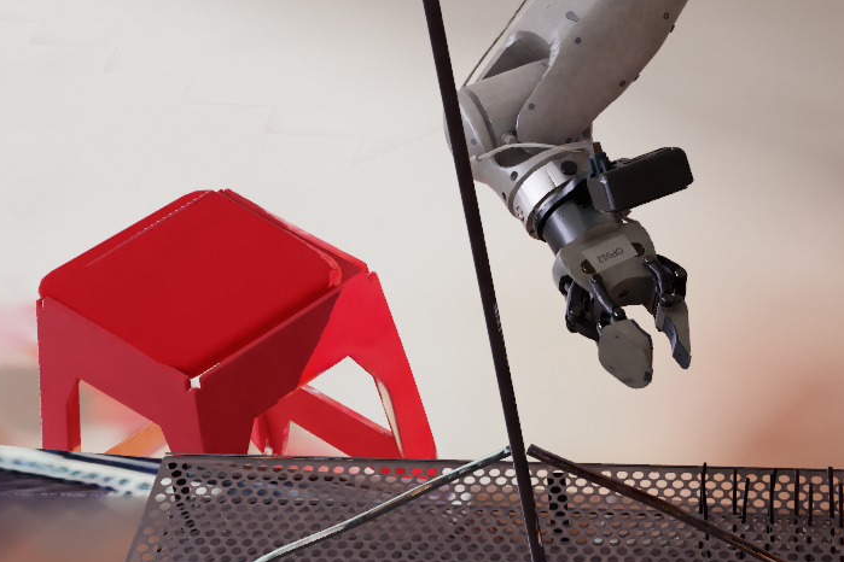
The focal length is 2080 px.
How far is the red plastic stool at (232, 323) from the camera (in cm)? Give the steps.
Actual span ≈ 36.1 cm
Endpoints: (36, 322), (394, 324)
Span in the image = sqrt((394 - 36)^2 + (324 - 322)^2) = 358 px
Depth = focal length * actual span / span in the image = 2080 * 36.1 / 358 = 209.7 cm
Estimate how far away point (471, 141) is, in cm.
158.3
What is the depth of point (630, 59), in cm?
159.5
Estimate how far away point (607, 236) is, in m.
1.539
